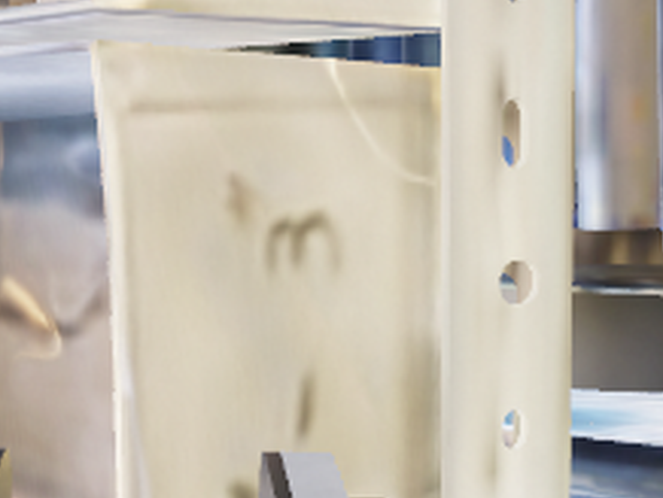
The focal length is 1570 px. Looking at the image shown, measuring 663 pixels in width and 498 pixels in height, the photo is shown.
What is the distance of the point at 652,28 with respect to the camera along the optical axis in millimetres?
481

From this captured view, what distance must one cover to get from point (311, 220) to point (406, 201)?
0.074 ft

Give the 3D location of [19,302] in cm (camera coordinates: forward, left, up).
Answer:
(38.3, 7.7, -1.3)

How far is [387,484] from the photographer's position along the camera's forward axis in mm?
265

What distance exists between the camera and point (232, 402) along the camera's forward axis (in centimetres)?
23.8

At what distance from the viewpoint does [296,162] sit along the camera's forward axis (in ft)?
0.810

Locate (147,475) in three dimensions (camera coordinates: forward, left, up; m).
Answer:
(0.226, 0.027, -0.033)

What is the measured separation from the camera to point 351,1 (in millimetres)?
251

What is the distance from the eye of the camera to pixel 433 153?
27.0 centimetres

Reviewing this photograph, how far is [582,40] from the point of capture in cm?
48.7

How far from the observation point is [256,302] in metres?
0.241

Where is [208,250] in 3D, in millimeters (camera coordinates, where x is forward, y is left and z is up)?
(234, 18, 0)

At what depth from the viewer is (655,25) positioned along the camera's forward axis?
481mm

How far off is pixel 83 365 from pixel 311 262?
0.127 metres
